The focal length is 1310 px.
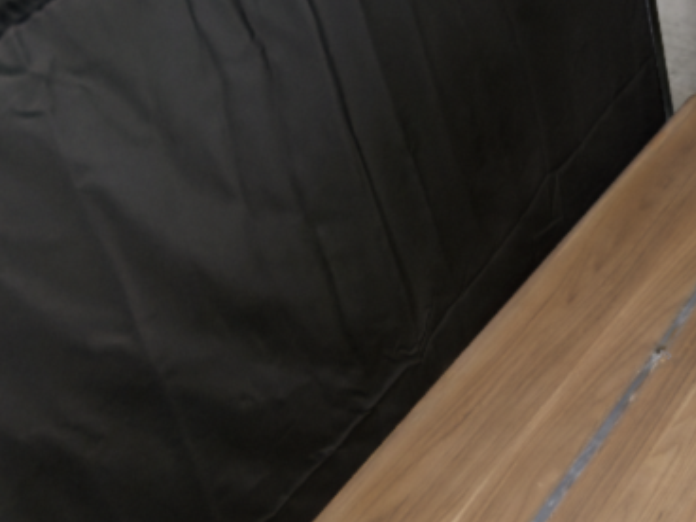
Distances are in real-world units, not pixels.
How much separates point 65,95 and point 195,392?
0.404 meters

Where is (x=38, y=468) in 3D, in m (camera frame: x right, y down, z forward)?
(-0.305, 0.204, 1.363)

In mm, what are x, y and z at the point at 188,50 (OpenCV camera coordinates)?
(-168, -223, 1391)

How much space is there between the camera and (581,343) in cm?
192.2

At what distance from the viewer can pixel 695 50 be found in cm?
230.7

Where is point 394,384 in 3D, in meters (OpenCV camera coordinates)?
(0.066, 0.172, 1.844)

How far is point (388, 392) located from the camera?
183.6cm

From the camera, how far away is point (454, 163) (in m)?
1.846

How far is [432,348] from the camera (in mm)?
1906

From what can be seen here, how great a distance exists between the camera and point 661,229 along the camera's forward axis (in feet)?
6.820

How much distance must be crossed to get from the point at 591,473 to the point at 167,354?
0.609 metres

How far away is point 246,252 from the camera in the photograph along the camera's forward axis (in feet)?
5.101

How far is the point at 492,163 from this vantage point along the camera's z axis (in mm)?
1926

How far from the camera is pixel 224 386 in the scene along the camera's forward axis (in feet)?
5.101
